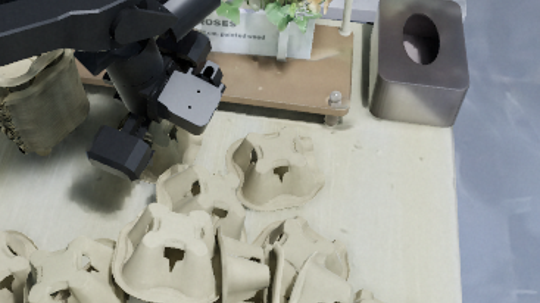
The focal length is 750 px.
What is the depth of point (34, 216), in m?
0.88
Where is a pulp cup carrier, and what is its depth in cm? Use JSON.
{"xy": [252, 269], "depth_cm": 70.2}
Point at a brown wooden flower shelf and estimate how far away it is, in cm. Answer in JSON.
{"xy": [320, 86], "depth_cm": 94.2}
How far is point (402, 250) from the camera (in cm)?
83.5
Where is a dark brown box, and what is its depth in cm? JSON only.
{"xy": [408, 74], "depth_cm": 90.7}
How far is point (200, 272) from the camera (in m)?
0.68
